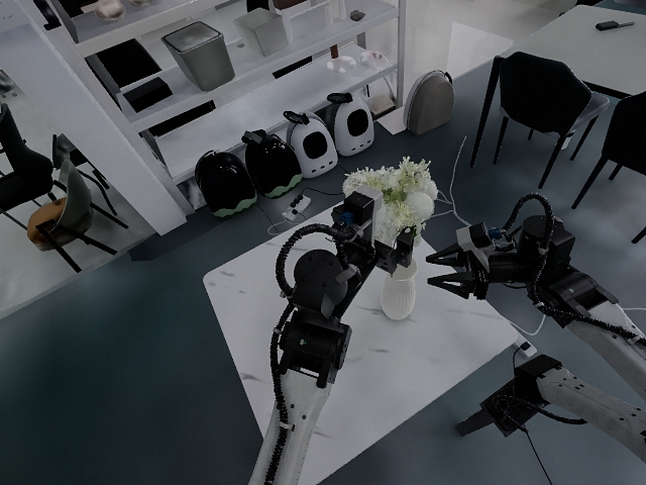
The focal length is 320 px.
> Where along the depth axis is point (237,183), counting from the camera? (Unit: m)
2.16 m
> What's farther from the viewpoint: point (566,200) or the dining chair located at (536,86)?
point (566,200)
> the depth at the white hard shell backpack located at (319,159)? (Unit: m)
2.35 m
